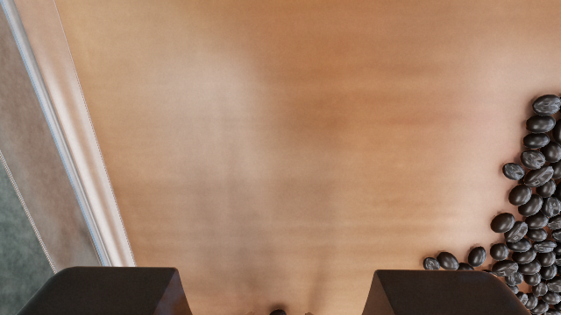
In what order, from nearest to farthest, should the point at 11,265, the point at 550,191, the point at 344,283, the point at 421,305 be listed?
the point at 421,305 < the point at 11,265 < the point at 550,191 < the point at 344,283

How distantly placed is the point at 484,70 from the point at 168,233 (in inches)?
5.36

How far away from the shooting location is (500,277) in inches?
5.78

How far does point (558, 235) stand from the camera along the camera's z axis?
5.23 inches

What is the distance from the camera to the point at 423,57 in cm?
10.9

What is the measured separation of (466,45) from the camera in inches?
4.21

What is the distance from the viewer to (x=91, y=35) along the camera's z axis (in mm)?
106

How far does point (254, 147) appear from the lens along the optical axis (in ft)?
0.400

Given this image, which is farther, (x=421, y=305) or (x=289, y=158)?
(x=289, y=158)

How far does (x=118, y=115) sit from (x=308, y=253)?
0.311 feet

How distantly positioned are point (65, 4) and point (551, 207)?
7.49 inches

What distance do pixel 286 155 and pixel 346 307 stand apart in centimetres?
8.5

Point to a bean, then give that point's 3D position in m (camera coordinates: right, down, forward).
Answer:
(546, 191), at (0.103, 0.013, 0.124)

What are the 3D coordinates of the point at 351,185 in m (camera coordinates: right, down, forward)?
(0.028, 0.011, 0.128)

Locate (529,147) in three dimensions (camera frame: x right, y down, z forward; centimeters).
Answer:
(9.1, -0.4, 11.8)

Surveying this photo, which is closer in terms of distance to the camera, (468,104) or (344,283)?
(468,104)

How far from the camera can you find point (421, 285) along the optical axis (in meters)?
0.048

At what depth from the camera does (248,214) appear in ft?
0.440
